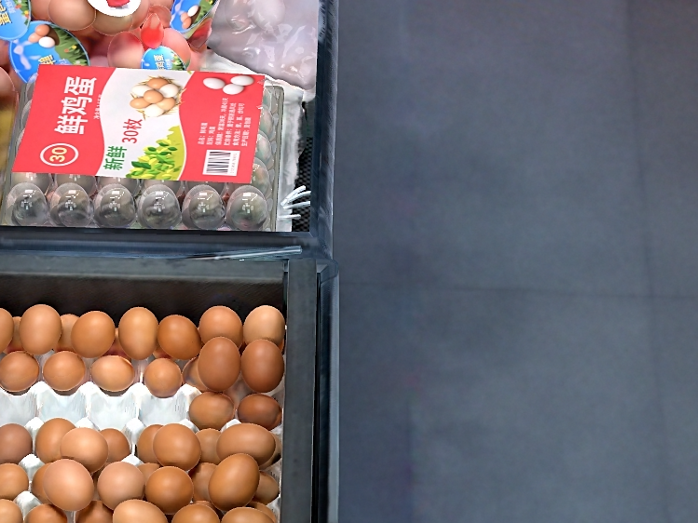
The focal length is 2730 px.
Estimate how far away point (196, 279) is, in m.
2.700
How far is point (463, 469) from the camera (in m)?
3.701
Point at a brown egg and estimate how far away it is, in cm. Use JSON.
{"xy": [257, 361], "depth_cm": 263.9}
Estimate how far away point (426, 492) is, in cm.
366.9
